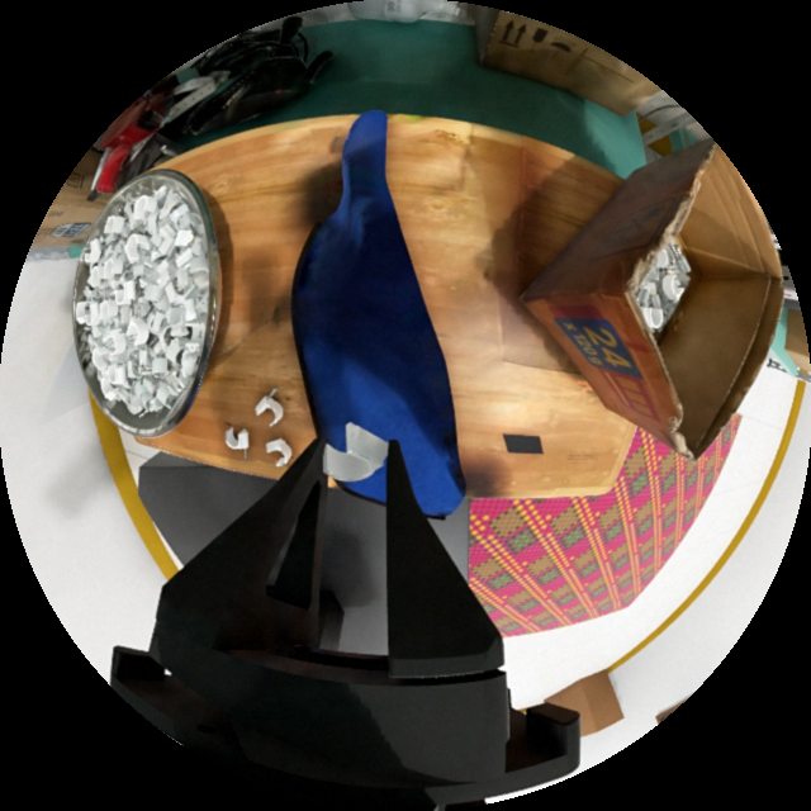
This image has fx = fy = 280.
Gripper needs to go left or right to reach the open cardboard box at <600, 288>? right
Tell me if the bowl at <124, 417> is further right than the fingers. Yes or no? no
What is the current distance between the fingertips and the blue cloth at <383, 314>? A rough figure will do. 12 cm
what's the forward distance to the bowl at <124, 417> from the fingertips along the approach axis
A rough figure will do. 6 cm
